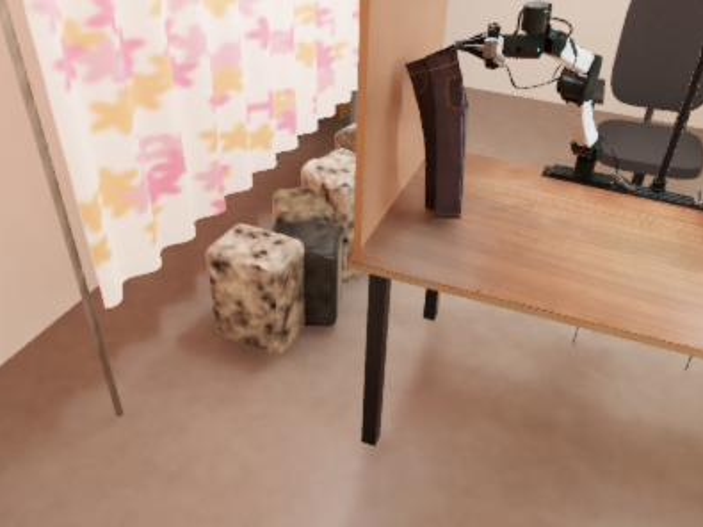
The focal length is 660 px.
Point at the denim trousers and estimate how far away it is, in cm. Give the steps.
Pixel: (444, 150)
Edges: (434, 52), (445, 218)
Apparent size = √((445 − 434)² + (218 − 52)²) = 166 px
Physical size ≈ 46.9 cm
Distance = focal length × physical size / apparent size = 660 × 46.9 / 166 = 186.5 cm
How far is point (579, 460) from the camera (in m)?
2.17
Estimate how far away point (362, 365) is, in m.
2.49
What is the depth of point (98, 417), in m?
2.25
